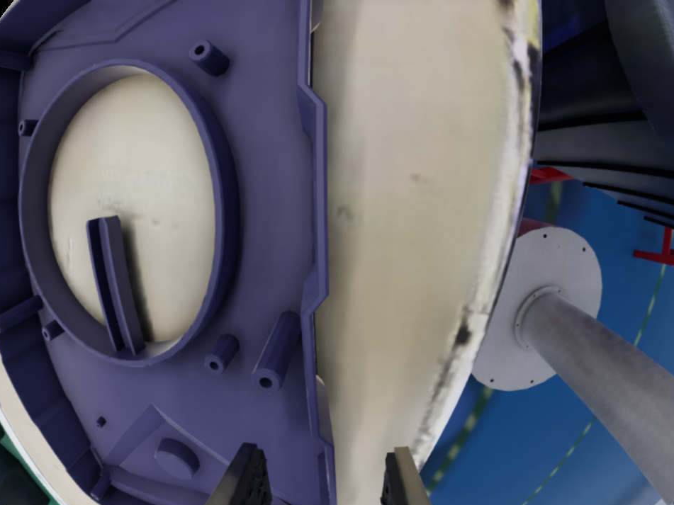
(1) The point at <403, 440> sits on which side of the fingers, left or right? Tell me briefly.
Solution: Right, judging by the image.
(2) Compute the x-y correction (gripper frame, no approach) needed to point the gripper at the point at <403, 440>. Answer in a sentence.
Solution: It's 31 millimetres to the right and 17 millimetres down.
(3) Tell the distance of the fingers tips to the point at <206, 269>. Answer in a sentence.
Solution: It measures 75 millimetres.
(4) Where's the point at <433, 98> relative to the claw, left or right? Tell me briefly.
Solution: The point at <433, 98>? right.
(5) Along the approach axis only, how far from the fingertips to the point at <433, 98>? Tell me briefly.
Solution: 14 millimetres or so.
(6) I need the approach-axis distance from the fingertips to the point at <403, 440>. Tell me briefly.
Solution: Estimated 41 millimetres.
